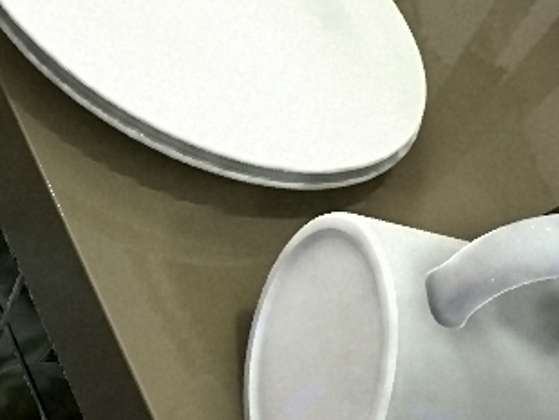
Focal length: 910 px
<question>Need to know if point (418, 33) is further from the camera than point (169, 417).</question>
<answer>Yes.</answer>
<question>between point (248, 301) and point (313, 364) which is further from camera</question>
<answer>point (248, 301)</answer>
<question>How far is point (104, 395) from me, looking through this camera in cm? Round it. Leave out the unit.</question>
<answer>29</answer>
